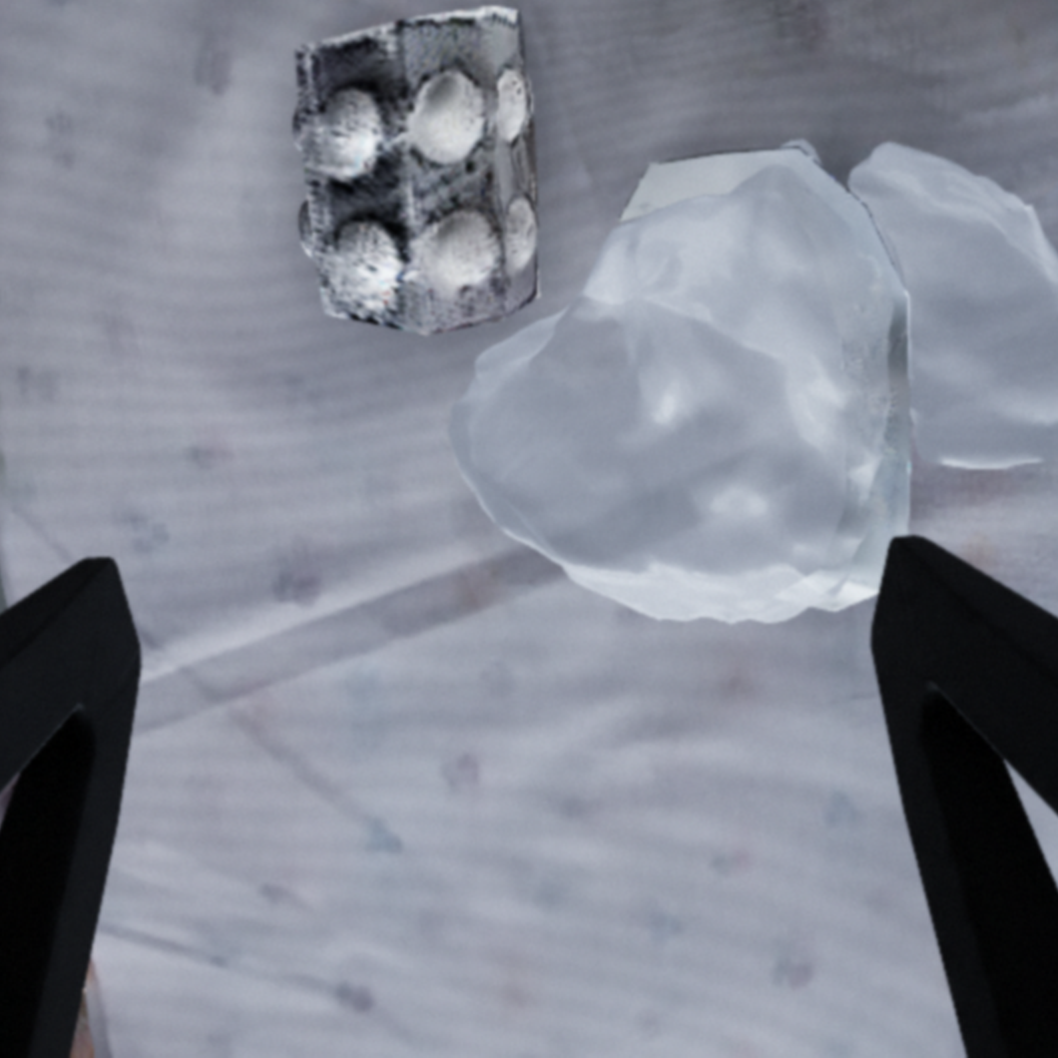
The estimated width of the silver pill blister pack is 3.6 cm.
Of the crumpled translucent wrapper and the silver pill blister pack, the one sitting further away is the crumpled translucent wrapper.
